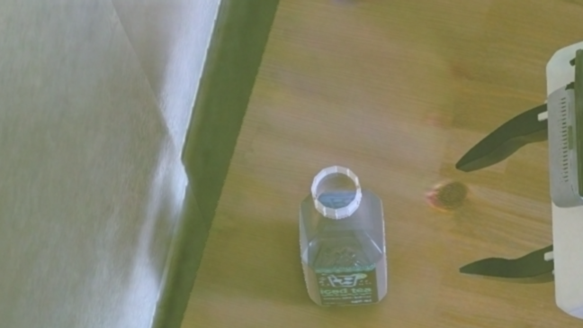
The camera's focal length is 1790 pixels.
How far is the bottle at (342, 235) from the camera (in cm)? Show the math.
Physical size ≈ 6.6 cm
Edge pixels: (299, 238), (384, 233)
Size in pixels = sqrt((384 - 299)^2 + (238 - 233)^2) = 85 px
Depth = focal length * physical size / size in pixels = 1790 * 6.6 / 85 = 139.0 cm
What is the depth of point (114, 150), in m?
1.285
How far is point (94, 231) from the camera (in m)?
1.271
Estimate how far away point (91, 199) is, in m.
1.251
